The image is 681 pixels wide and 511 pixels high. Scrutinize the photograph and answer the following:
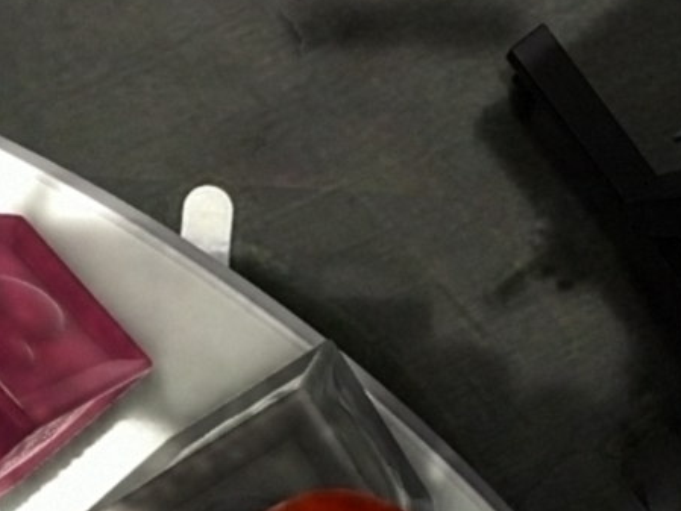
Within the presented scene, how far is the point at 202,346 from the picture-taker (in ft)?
0.502

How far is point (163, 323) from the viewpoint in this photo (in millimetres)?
154

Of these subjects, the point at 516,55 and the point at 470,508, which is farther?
the point at 516,55

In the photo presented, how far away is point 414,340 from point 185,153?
475mm

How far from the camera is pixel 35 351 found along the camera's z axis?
0.407 feet

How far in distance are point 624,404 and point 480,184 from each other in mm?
435

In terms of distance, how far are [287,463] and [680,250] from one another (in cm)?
80.4

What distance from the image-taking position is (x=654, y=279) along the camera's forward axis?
85.3 cm

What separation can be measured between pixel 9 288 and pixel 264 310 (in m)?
0.058

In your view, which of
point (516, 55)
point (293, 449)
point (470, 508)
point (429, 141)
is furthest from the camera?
point (429, 141)

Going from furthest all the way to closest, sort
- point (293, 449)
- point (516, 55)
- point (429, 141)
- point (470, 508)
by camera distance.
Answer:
point (429, 141) → point (516, 55) → point (470, 508) → point (293, 449)

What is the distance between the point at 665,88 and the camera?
84.2 centimetres

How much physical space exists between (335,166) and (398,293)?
0.749 feet

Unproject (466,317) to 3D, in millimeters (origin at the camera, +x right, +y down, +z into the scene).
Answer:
(208, 103, 879)

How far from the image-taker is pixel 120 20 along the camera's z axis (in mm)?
905

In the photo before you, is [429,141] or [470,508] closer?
[470,508]

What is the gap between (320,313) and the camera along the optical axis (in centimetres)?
89.8

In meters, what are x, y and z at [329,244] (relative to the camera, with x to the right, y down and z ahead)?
(-0.014, -0.016, 0.892)

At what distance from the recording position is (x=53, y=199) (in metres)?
0.155

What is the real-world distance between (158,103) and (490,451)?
0.779 m

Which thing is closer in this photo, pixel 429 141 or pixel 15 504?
pixel 15 504

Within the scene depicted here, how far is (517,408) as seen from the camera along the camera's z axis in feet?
2.880

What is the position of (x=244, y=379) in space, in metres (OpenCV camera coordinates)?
(-0.026, 0.034, 0.152)
